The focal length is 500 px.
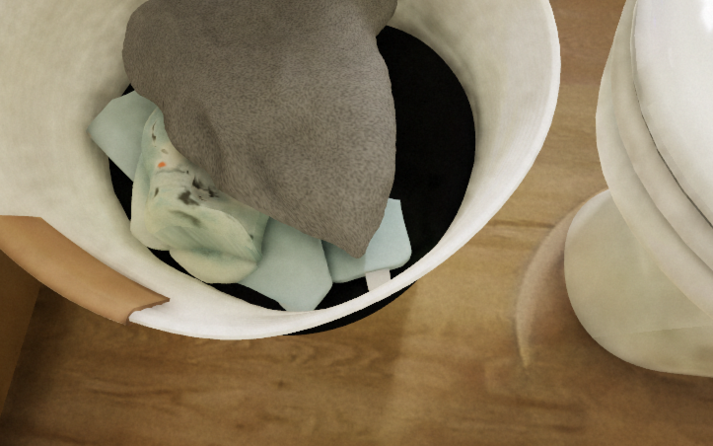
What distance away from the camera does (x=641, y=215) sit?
9.68 inches

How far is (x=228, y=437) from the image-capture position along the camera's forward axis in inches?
23.04

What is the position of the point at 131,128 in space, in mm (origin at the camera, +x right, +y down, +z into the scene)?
(-211, -88, 470)

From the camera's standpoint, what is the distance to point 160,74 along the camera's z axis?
39.3cm

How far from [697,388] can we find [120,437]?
670 mm

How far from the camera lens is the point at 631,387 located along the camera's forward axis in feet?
1.845

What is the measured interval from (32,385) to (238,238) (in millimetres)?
423

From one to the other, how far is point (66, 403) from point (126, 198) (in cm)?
30.7

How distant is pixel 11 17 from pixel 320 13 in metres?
0.241

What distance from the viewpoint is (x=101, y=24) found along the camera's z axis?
47.0 cm

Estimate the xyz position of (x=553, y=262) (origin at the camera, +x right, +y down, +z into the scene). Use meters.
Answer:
(0.245, 0.050, 0.617)

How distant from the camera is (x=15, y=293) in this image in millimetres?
541

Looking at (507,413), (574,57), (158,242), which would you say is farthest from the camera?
(574,57)

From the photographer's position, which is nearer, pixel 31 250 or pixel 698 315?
pixel 31 250

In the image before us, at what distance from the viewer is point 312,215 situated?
1.248 ft

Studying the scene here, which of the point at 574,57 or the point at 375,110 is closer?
the point at 375,110

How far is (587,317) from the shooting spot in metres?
0.577
